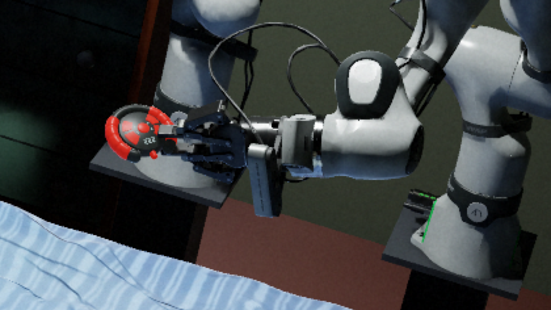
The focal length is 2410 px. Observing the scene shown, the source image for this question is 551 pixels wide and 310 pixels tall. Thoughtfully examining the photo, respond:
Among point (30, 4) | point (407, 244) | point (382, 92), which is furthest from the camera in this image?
point (30, 4)

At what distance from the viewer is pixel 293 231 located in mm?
4863

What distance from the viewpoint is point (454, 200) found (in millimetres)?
3840

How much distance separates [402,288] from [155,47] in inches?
29.08

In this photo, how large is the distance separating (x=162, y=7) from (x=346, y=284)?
720mm

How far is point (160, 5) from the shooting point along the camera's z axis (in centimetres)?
433.7

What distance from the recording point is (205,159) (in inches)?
132.35

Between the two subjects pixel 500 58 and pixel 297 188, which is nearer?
pixel 500 58

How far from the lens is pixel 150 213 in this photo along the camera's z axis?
13.124 ft

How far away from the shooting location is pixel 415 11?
4.69 metres

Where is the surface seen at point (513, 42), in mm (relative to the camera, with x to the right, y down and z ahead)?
(370, -174, 3748)

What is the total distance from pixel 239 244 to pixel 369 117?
59.16 inches

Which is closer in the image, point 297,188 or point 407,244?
point 407,244

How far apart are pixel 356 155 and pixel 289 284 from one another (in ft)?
4.62

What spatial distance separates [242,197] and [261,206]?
1630 mm

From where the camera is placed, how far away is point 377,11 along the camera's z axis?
4.71 m

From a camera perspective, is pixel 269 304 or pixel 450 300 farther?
pixel 450 300

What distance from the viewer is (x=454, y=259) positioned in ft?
12.65

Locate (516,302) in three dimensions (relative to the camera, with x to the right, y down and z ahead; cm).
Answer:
(47.9, 29.4, 479.7)

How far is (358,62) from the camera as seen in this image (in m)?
3.32

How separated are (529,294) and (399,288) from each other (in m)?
0.28

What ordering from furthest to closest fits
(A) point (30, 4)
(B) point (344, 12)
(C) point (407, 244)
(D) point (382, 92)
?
(B) point (344, 12) > (A) point (30, 4) > (C) point (407, 244) > (D) point (382, 92)

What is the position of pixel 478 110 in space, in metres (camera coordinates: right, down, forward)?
(0.317, -0.069, 3.765)
